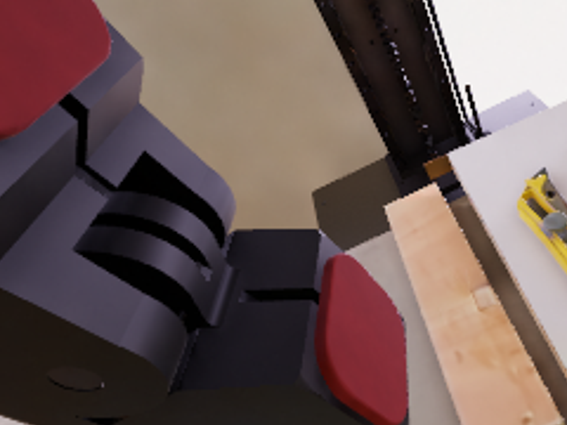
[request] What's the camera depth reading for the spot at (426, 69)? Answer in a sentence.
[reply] The camera sees the spot at (426, 69) at a depth of 71.5cm.
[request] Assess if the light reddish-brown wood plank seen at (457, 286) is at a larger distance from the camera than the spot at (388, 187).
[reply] Nope
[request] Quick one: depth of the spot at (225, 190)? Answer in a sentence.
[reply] The image puts the spot at (225, 190) at a depth of 9.7cm.
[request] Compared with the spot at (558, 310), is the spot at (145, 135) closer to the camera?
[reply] Yep
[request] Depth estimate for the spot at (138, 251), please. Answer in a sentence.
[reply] Seen from the camera, the spot at (138, 251) lies at a depth of 7.6cm.
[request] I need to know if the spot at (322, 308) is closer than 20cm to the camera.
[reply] Yep
